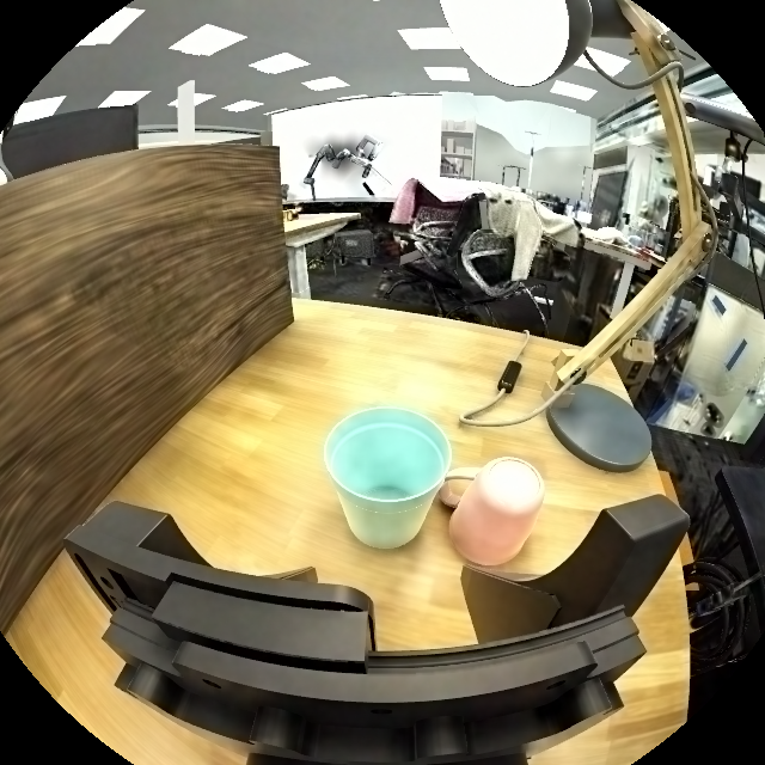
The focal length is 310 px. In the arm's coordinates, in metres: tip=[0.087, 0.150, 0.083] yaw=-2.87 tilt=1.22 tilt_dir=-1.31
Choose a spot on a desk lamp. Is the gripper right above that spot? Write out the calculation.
Desk lamp: at (489, 42)
Going straight down, the gripper lands at: (386, 603)
Error right in the picture ≈ 0.083 m
Error up in the picture ≈ 0.230 m
Picture right, in the arm's axes = (cos(yaw), sin(yaw)) = (cos(-2.87), sin(-2.87)) = (-0.963, -0.268)
Picture up, in the arm's axes = (-sin(yaw), cos(yaw)) = (0.268, -0.963)
Move = error right × picture right + error up × picture up = 0.083 × (-0.963, -0.268) + 0.230 × (0.268, -0.963) = (-0.018, -0.244) m
Goal = tip + move = (0.087, 0.150) + (-0.018, -0.244) = (0.069, -0.094) m
Length of the move = √((-0.018)² + (-0.244)²) = 0.245 m
Lined up (within 0.02 m)? 0.245 ≥ 0.02, so no
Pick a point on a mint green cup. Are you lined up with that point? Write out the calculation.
Mint green cup: at (397, 479)
Going straight down, the gripper lands at: (386, 603)
Error right in the picture ≈ 0.009 m
Error up in the picture ≈ 0.096 m
Picture right, in the arm's axes = (cos(yaw), sin(yaw)) = (cos(-2.87), sin(-2.87)) = (-0.963, -0.268)
Picture up, in the arm's axes = (-sin(yaw), cos(yaw)) = (0.268, -0.963)
Move = error right × picture right + error up × picture up = 0.009 × (-0.963, -0.268) + 0.096 × (0.268, -0.963) = (0.017, -0.095) m
Goal = tip + move = (0.087, 0.150) + (0.017, -0.095) = (0.104, 0.055) m
Length of the move = √(0.017² + (-0.095)²) = 0.097 m
Lined up (within 0.02 m)? 0.097 ≥ 0.02, so no
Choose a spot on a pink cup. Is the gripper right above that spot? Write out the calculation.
Pink cup: at (485, 520)
Going straight down, the gripper lands at: (386, 603)
Error right in the picture ≈ 0.061 m
Error up in the picture ≈ 0.037 m
Picture right, in the arm's axes = (cos(yaw), sin(yaw)) = (cos(-2.87), sin(-2.87)) = (-0.963, -0.268)
Picture up, in the arm's axes = (-sin(yaw), cos(yaw)) = (0.268, -0.963)
Move = error right × picture right + error up × picture up = 0.061 × (-0.963, -0.268) + 0.037 × (0.268, -0.963) = (-0.049, -0.052) m
Goal = tip + move = (0.087, 0.150) + (-0.049, -0.052) = (0.038, 0.098) m
Length of the move = √((-0.049)² + (-0.052)²) = 0.071 m
Lined up (within 0.02 m)? 0.071 ≥ 0.02, so no
